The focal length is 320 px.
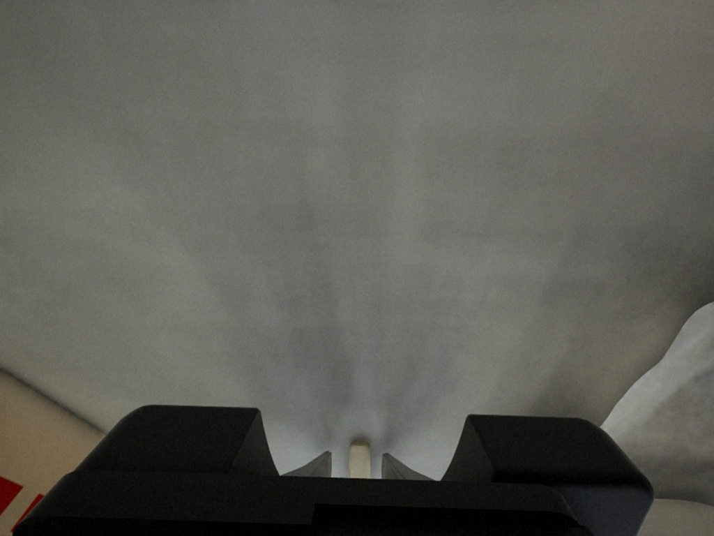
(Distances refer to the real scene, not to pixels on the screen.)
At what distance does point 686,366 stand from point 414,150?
0.331 feet

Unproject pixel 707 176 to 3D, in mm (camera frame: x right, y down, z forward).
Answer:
(78, -20, 71)

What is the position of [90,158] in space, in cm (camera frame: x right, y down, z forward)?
(-6.4, -2.6, 7.6)

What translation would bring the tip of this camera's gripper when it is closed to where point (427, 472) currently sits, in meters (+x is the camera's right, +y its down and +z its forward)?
(0.034, 0.012, 0.011)

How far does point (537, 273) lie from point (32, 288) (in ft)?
0.506

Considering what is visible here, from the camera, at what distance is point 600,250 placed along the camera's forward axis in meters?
0.082

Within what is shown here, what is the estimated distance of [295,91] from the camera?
2.59 inches

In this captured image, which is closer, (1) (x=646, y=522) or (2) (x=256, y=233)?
(2) (x=256, y=233)

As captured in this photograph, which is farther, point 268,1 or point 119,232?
point 119,232

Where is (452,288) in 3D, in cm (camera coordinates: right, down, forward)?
(2.8, 0.6, 9.2)

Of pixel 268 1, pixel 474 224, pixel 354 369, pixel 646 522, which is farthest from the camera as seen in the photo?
pixel 646 522

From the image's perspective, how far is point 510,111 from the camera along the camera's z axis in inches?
2.58

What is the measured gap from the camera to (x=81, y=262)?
94 mm

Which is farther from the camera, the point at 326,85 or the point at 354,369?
the point at 354,369

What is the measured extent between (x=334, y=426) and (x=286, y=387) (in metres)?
0.031

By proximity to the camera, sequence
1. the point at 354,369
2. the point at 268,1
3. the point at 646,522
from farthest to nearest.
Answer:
the point at 646,522
the point at 354,369
the point at 268,1

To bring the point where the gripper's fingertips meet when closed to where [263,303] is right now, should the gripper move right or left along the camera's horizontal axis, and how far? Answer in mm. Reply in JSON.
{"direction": "left", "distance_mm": 29}

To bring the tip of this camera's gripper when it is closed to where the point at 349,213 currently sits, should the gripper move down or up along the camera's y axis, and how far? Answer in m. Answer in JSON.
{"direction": "up", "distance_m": 0.101}

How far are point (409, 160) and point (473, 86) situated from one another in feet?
0.061

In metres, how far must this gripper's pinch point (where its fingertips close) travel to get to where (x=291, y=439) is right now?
0.031

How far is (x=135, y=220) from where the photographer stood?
8.5 cm

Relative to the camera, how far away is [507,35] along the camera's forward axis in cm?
5.9

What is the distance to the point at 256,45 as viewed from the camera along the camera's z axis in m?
0.062

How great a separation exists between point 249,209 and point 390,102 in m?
0.042

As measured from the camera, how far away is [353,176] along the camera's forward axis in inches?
2.96

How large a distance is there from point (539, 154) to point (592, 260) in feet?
0.115

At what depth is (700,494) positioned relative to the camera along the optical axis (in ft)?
0.488
